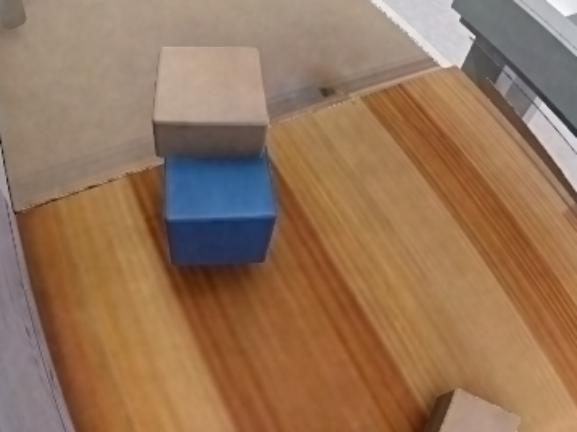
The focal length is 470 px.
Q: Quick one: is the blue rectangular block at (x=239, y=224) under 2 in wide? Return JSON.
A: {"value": true}
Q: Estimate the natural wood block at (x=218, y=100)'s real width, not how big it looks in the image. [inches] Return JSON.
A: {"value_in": 1.1}
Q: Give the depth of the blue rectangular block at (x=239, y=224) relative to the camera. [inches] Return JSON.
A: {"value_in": 4.6}
